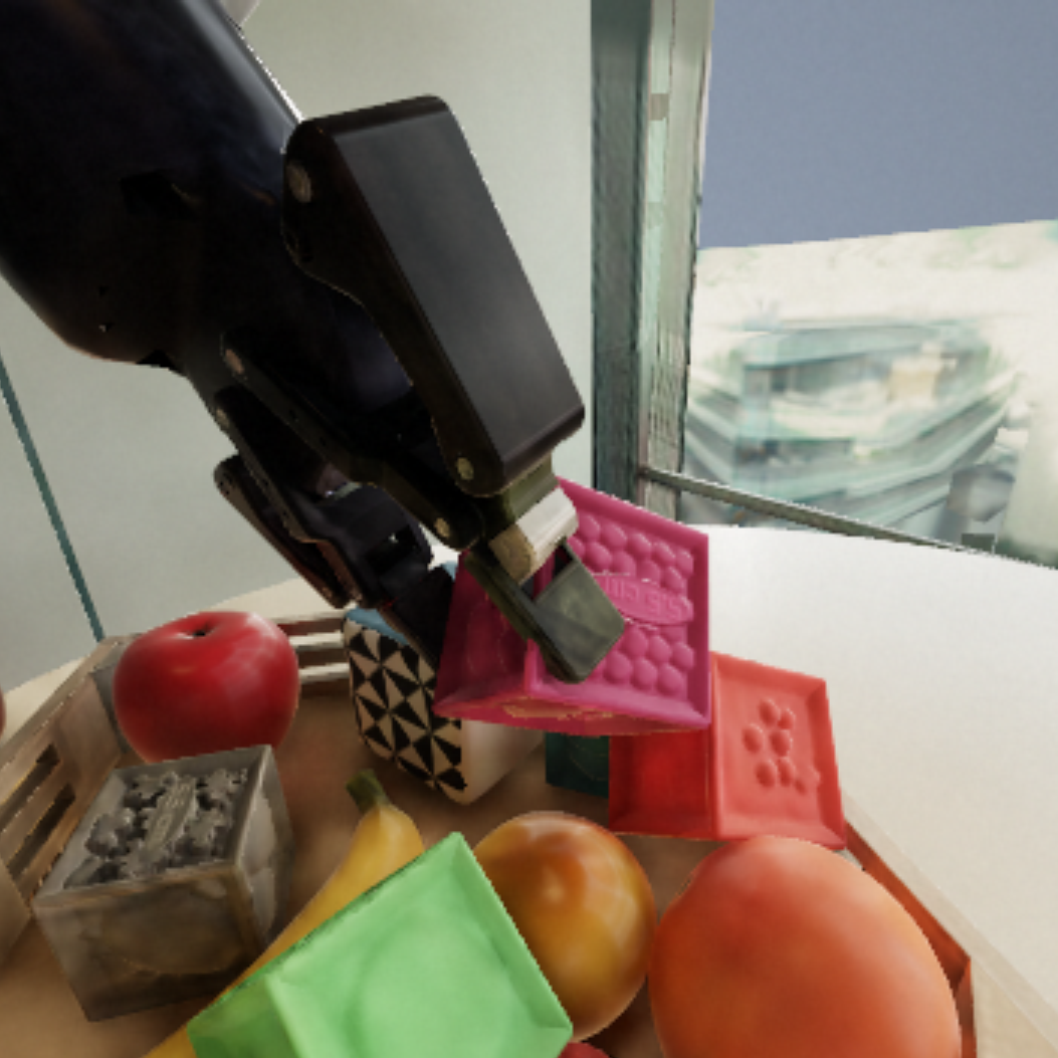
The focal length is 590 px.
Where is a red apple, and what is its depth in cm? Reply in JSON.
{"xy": [179, 682], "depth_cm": 23.7}
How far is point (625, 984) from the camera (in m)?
0.153
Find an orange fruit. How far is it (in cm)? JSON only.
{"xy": [812, 1050], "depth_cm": 12.0}
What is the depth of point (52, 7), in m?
0.098
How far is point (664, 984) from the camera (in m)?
0.144
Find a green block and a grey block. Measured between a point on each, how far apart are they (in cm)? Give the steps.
Green block: at (468, 1017), depth ≈ 12.8 cm
Grey block: at (170, 926), depth ≈ 17.4 cm
Gap in the image plane ≈ 9.4 cm
Depth gap = 17.4 - 12.8 = 4.6 cm
Distance = √(gap in the image plane² + depth gap²) = √(9.4² + 4.6²) = 10.5 cm
